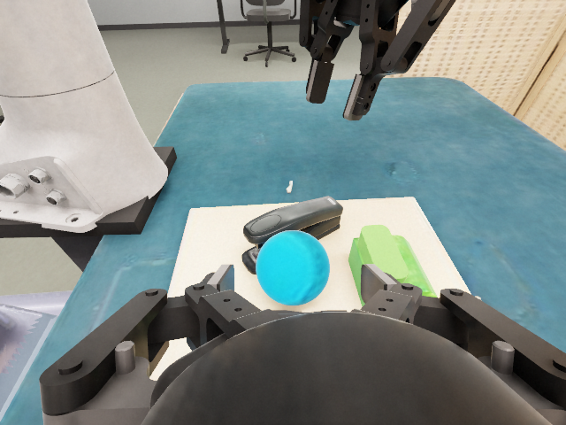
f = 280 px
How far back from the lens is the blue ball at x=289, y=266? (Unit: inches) 8.7 in
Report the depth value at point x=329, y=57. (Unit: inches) 10.3 in
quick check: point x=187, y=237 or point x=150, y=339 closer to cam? Point x=150, y=339
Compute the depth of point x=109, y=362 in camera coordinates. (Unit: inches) 3.0 in
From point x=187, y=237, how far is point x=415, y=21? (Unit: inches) 11.4 in
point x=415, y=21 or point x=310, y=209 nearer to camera Point x=415, y=21
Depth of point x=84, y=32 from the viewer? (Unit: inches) 10.0 in
